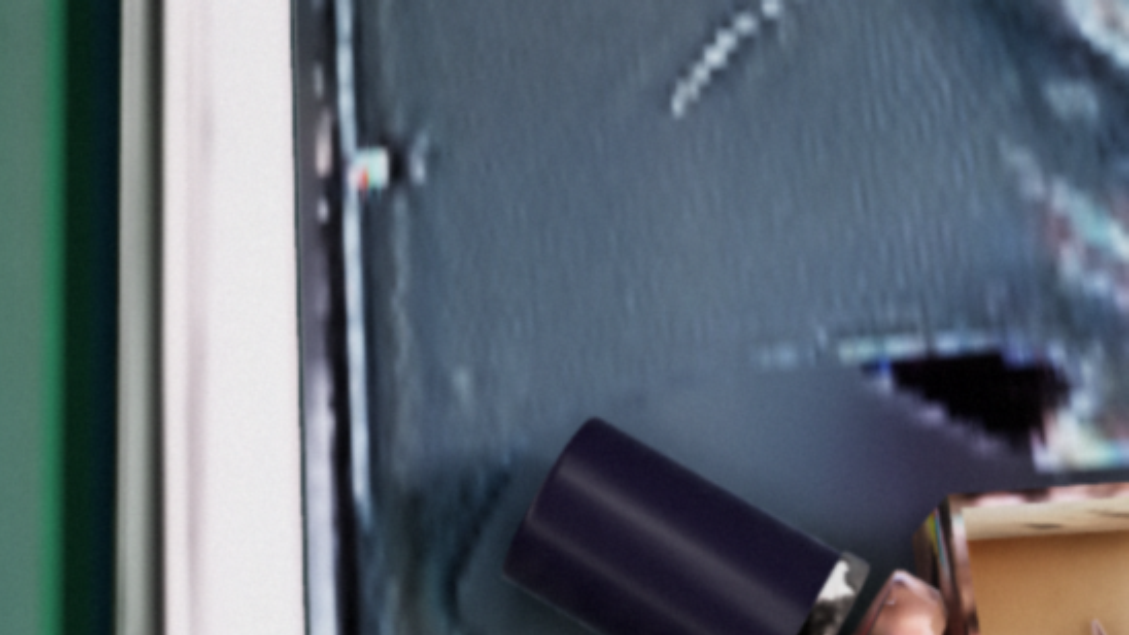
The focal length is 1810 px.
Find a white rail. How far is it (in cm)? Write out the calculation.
Position in the image: (240, 421)
Opposite edges: (113, 412), (298, 412)
Span in pixels = 298 - 113 = 185 px
Physical span: about 6.5 cm
Depth = focal length * physical span / span in pixels = 1810 * 6.5 / 185 = 63.6 cm
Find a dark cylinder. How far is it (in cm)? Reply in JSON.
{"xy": [685, 547], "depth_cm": 54.6}
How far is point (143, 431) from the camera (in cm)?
62.6
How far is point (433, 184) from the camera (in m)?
0.650
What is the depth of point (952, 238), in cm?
63.1
